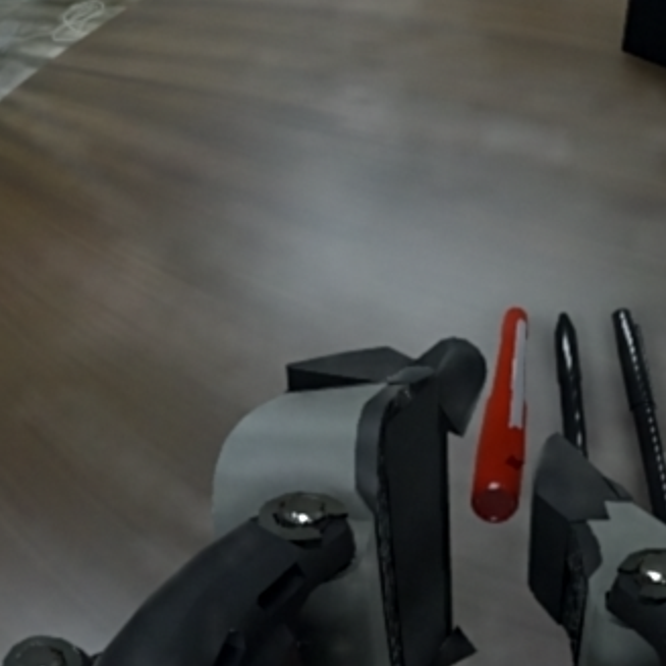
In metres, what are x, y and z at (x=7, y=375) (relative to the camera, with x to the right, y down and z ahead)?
(-0.181, 0.032, 0.281)

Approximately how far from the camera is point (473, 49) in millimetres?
367

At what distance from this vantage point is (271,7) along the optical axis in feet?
1.55

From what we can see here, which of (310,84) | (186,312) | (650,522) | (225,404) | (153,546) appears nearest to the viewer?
(650,522)

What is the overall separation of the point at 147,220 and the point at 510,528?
256 millimetres

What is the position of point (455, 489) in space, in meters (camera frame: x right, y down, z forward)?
(0.043, 0.060, 0.204)

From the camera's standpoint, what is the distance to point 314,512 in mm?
54

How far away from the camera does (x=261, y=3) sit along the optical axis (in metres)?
0.48

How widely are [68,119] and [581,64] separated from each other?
41.5 centimetres

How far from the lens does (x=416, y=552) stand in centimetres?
7.8

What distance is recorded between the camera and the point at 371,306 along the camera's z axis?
25.8cm

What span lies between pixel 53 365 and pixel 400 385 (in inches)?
10.15

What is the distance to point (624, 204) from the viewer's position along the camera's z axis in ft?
0.85

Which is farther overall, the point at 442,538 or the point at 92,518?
the point at 92,518

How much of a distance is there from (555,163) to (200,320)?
207mm

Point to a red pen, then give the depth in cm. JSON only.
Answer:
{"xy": [497, 422], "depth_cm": 12.2}

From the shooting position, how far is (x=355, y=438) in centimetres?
6.5

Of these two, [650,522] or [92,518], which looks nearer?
[650,522]
